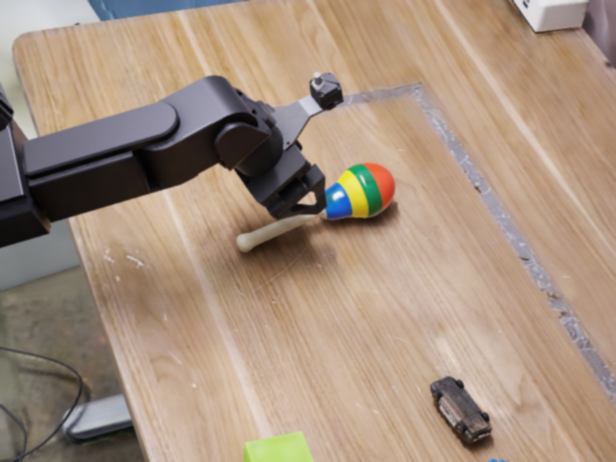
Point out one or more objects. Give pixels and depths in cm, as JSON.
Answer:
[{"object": "black toy car", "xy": [473, 429], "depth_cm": 125.0}, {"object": "maraca", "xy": [358, 197], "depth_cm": 142.5}]

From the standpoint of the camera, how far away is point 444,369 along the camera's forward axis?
4.359 ft

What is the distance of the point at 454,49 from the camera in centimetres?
169.5

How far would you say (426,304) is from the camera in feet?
4.549

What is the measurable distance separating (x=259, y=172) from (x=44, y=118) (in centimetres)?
34.6

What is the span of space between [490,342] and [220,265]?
11.60 inches

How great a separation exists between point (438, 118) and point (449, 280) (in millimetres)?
264

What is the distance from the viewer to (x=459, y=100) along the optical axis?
1625 millimetres

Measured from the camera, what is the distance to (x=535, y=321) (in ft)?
4.540

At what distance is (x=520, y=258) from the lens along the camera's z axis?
4.745 ft

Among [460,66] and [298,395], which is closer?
[298,395]

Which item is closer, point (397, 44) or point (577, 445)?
point (577, 445)

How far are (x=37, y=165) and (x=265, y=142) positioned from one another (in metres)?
0.222

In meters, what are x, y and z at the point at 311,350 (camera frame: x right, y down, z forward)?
(0.003, 0.121, 1.329)

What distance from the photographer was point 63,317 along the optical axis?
244.3cm

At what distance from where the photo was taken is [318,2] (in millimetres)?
1738

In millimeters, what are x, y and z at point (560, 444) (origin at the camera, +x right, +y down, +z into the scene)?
(246, 207, 1277)

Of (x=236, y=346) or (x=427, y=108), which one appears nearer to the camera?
(x=236, y=346)
